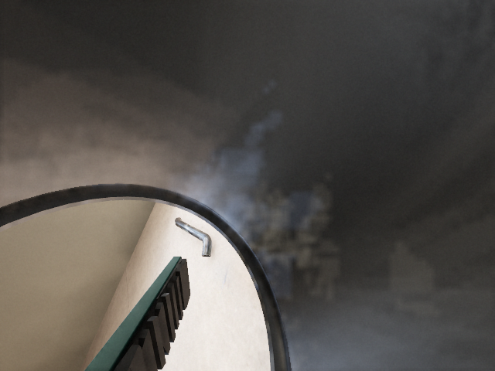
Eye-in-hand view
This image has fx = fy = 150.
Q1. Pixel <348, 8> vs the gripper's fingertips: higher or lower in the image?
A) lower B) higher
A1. B) higher

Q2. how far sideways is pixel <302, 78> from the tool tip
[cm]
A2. Right: 1.9 cm.

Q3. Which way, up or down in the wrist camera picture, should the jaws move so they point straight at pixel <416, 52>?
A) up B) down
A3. A) up

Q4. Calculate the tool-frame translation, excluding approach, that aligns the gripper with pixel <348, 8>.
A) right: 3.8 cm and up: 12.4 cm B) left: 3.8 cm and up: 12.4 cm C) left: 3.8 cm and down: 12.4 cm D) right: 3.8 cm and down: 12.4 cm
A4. A) right: 3.8 cm and up: 12.4 cm

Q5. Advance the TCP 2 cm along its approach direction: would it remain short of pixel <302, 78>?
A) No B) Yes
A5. A) No

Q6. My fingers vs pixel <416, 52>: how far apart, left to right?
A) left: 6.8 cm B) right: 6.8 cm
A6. B) right: 6.8 cm

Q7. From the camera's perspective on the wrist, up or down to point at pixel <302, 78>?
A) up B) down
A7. A) up

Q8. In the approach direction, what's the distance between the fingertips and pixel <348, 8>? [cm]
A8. 1.2 cm.

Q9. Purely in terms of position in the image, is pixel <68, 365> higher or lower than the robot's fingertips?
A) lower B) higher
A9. A) lower

